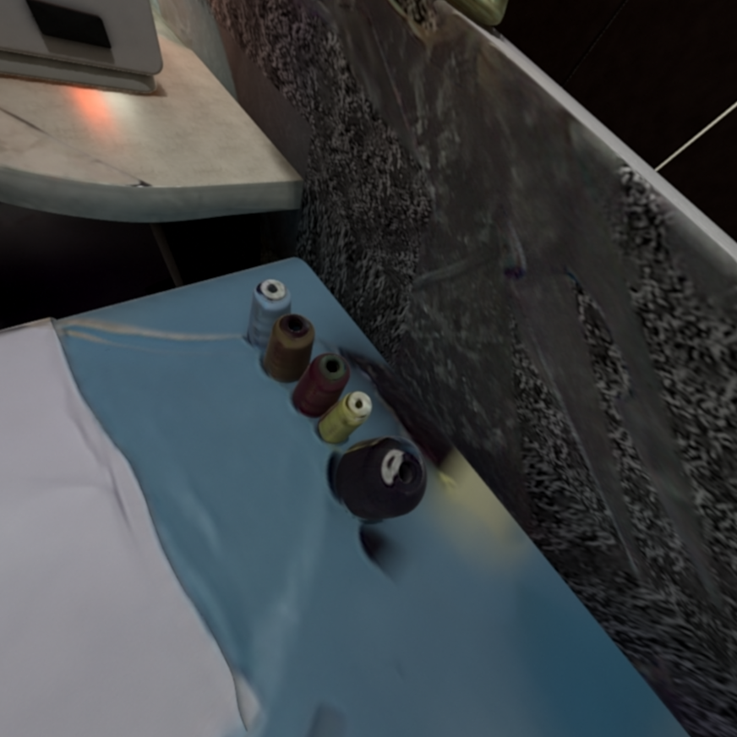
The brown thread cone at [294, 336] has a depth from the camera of 28.1 centimeters.
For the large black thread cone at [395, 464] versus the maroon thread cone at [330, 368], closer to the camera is the large black thread cone.
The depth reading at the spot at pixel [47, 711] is 23.9 centimeters.
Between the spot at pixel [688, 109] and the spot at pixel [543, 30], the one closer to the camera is the spot at pixel [688, 109].
